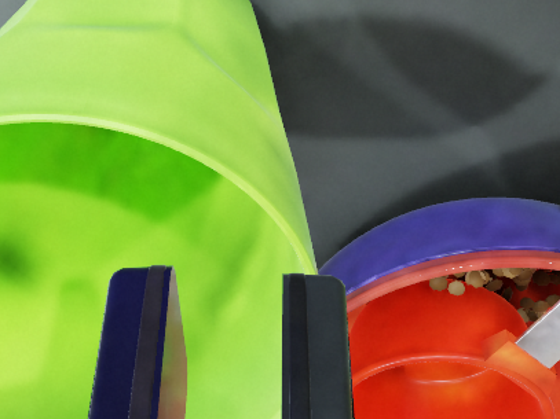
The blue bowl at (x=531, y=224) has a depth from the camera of 255mm.
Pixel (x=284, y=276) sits 105mm from the camera.
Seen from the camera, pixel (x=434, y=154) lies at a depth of 280mm.
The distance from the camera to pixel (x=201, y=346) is 210mm.
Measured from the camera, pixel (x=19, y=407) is 199mm away.
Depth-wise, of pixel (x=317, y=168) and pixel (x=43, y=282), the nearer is pixel (x=43, y=282).
